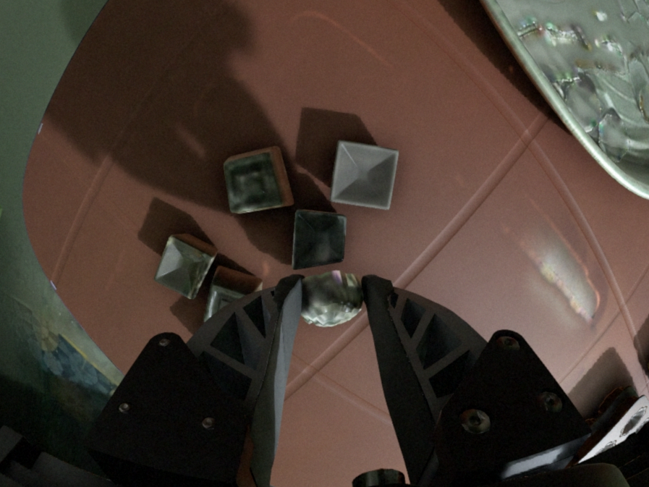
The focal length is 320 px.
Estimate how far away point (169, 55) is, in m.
0.119
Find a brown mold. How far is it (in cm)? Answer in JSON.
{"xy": [603, 418], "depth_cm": 16.2}
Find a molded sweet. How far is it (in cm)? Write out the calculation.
Pixel: (365, 187)
Edge pixels: (333, 170), (394, 179)
Size in pixels = sqrt((394 - 333)^2 + (179 - 170)^2) = 62 px
Actual size: about 2.3 cm
Distance = focal length * actual size / size in pixels = 320 * 2.3 / 62 = 11.9 cm
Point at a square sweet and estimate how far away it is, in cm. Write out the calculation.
Pixel: (322, 236)
Edge pixels: (317, 266), (321, 211)
Size in pixels = sqrt((321 - 317)^2 + (266 - 211)^2) = 55 px
Actual size: about 2.2 cm
Distance = focal length * actual size / size in pixels = 320 * 2.2 / 55 = 12.8 cm
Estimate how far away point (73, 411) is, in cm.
110.2
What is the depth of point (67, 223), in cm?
13.4
